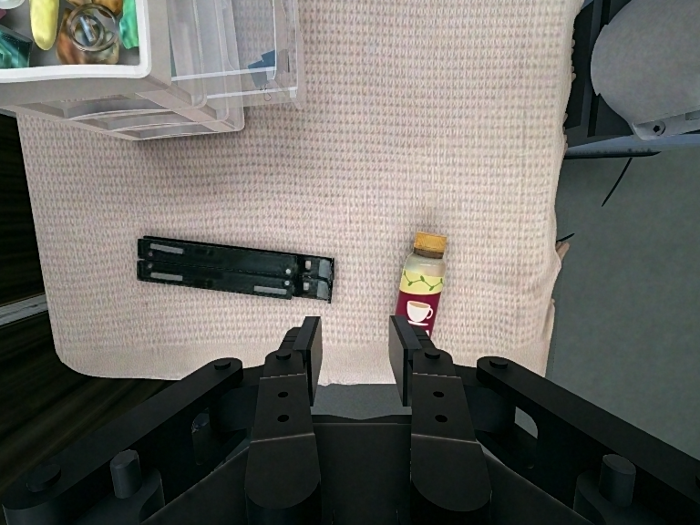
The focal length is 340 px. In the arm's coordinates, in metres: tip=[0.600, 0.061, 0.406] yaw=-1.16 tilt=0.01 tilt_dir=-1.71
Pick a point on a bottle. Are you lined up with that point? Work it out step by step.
Bottle: at (420, 268)
Spot straight below the gripper: (349, 240)
Gap right in the image ≈ 0.086 m
Gap up in the image ≈ -0.029 m
Image right, in the arm's axes = (cos(yaw), sin(yaw)) = (cos(-1.16), sin(-1.16)) = (0.399, -0.917)
Image up, in the arm's axes = (-sin(yaw), cos(yaw)) = (0.917, 0.399)
Move = gap right × image right + gap up × image up = 0.086 × (0.399, -0.917) + (-0.029) × (0.917, 0.399) = (0.008, -0.090) m
Target = tip + move = (0.600, 0.061) + (0.008, -0.090) = (0.608, -0.029) m
Length of the move = √(0.008² + (-0.090)²) = 0.090 m
Lined up (within 0.02 m)? 0.090 ≥ 0.02, so no
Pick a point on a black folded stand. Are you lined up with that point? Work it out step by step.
Black folded stand: at (221, 273)
Spot straight below the gripper: (349, 240)
Gap right in the image ≈ -0.177 m
Gap up in the image ≈ -0.040 m
Image right, in the arm's axes = (cos(yaw), sin(yaw)) = (cos(-1.16), sin(-1.16)) = (0.399, -0.917)
Image up, in the arm's axes = (-sin(yaw), cos(yaw)) = (0.917, 0.399)
Move = gap right × image right + gap up × image up = -0.177 × (0.399, -0.917) + (-0.040) × (0.917, 0.399) = (-0.107, 0.146) m
Target = tip + move = (0.600, 0.061) + (-0.107, 0.146) = (0.493, 0.207) m
Length of the move = √((-0.107)² + 0.146²) = 0.181 m
Lined up (within 0.02 m)? 0.181 ≥ 0.02, so no
